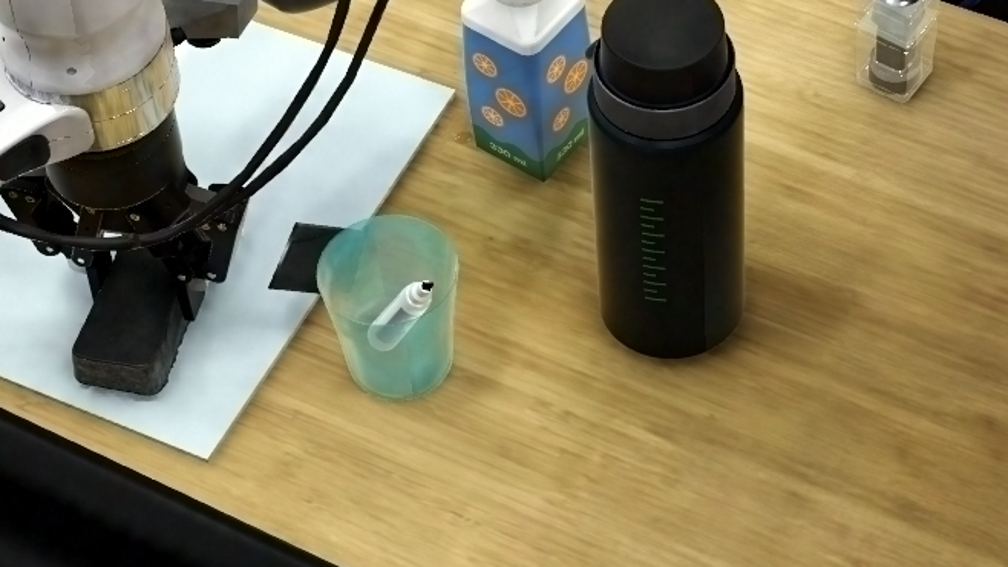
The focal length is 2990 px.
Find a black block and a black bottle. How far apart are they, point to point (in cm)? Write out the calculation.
Black block: at (111, 334), depth ≈ 167.8 cm
Black bottle: at (654, 195), depth ≈ 156.2 cm
Offset in the image plane ≈ 30.6 cm
Depth offset = 167.8 − 156.2 = 11.6 cm
Straight-line distance = √(offset in the image plane² + depth offset²) = √(30.6² + 11.6²) = 32.7 cm
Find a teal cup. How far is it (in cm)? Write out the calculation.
Location: (369, 281)
Opposite edges: (387, 214), (387, 399)
Apparent span = 399 − 214 = 185 px
True span ≈ 10.4 cm
Depth = focal length × true span / apparent span = 2990 × 10.4 / 185 = 168.1 cm
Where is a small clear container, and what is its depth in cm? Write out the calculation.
Location: (881, 69)
Opposite edges: (854, 24), (935, 35)
Apparent span = √((935 − 854)² + (35 − 24)²) = 82 px
True span ≈ 5.0 cm
Depth = focal length × true span / apparent span = 2990 × 5.0 / 82 = 182.3 cm
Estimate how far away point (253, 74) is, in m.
1.832
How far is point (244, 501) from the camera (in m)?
1.638
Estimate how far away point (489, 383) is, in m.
1.675
